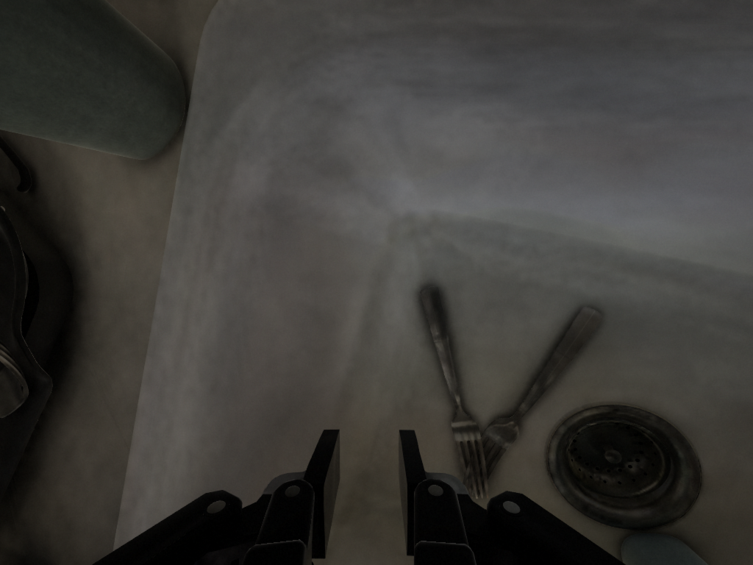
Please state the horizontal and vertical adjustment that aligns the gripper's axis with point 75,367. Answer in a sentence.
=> Lining up the fingers on point 75,367 means moving them 0.187 m to the left and 0.021 m up.
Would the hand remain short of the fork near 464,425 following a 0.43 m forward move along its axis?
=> no
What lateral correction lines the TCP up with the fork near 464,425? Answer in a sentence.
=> The TCP must translate sideways to align with the fork near 464,425, by 0.092 m to the right.
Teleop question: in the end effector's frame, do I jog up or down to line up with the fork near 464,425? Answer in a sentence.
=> For pointing at the fork near 464,425, the required vertical shift in the gripper frame is down.
